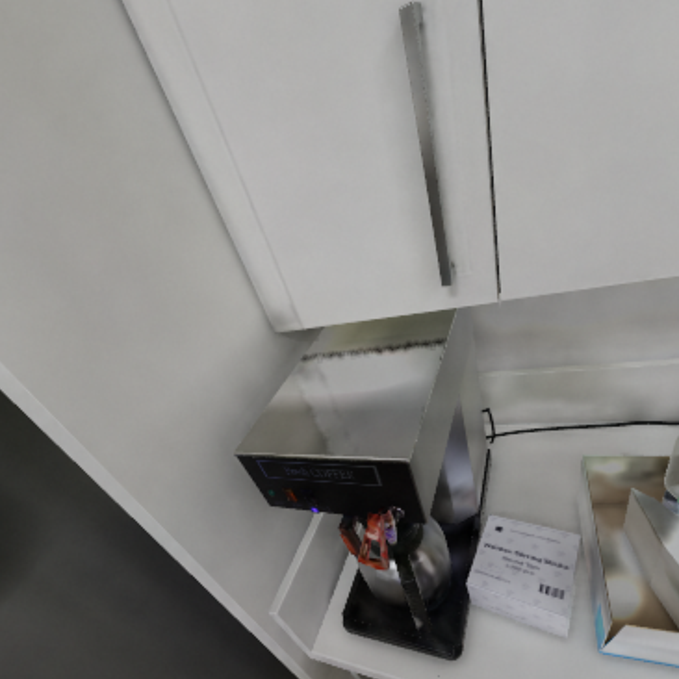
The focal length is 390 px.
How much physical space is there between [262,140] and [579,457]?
815 millimetres

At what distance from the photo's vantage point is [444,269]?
18.85 inches

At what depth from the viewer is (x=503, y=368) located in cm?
90.5

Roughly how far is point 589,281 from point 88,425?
54.4 centimetres

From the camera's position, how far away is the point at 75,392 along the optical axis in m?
0.361

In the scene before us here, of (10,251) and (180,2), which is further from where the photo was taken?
(180,2)

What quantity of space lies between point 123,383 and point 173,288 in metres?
0.133

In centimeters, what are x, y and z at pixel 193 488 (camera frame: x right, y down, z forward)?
(-18.2, 19.6, 45.4)

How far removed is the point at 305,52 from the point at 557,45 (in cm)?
22.6

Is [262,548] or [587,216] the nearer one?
[587,216]

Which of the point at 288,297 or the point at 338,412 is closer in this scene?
the point at 338,412

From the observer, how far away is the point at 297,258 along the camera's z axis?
575 mm

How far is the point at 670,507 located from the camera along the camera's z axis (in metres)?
0.534

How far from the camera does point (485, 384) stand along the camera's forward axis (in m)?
0.921

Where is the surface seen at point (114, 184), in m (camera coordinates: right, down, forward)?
(-0.229, -0.139, 0.448)

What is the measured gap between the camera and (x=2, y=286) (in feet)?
1.097

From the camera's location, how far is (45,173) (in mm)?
388
